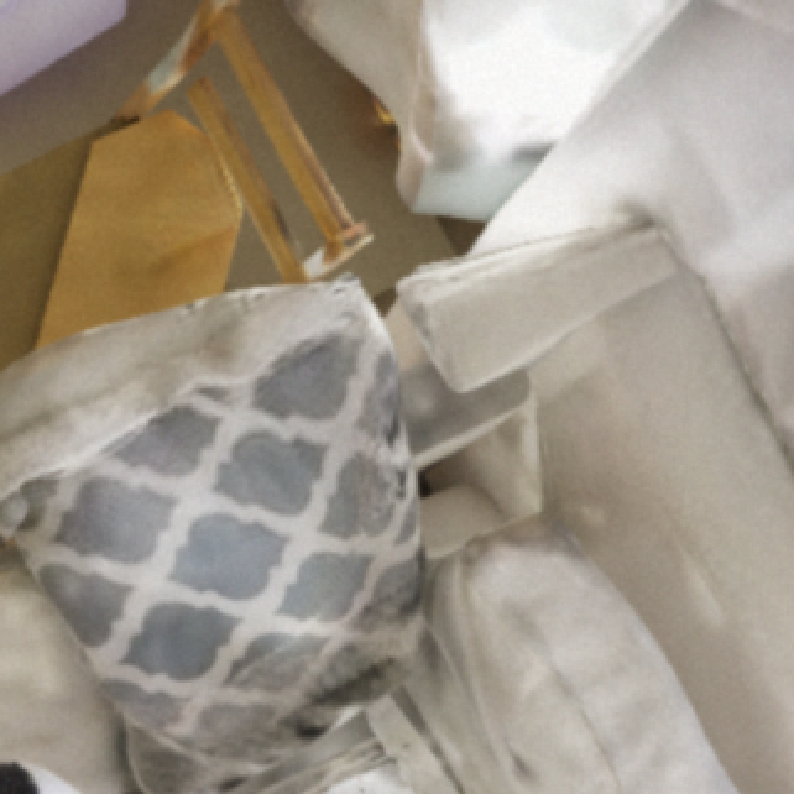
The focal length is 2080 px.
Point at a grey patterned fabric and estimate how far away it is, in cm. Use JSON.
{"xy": [238, 416], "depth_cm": 182.6}
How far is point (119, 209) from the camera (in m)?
2.208
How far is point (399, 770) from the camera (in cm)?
176.7
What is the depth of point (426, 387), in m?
1.953
